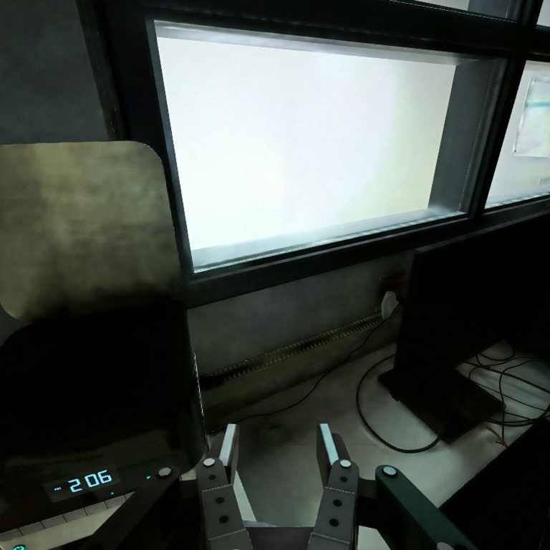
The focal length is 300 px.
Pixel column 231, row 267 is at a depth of 68.3 centimeters.
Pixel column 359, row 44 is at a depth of 63.4 centimeters.
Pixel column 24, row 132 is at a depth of 36.5 centimeters.
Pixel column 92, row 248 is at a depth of 35.4 centimeters.
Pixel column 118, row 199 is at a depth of 34.2 centimeters.
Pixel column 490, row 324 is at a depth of 71.7 centimeters.
